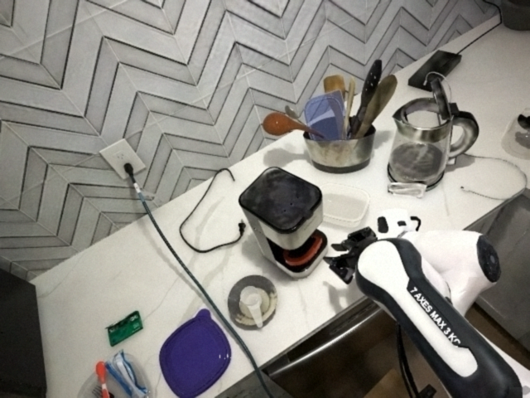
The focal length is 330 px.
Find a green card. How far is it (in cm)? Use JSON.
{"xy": [128, 324], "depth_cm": 91.5}
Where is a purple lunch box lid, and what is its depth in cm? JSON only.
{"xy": [182, 351], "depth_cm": 84.7}
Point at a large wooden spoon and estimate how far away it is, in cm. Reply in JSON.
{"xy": [389, 89], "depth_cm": 88.0}
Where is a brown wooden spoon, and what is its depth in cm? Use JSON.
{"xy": [279, 120], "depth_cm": 94.6}
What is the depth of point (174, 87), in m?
0.915
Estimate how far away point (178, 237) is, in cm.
106.9
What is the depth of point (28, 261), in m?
1.050
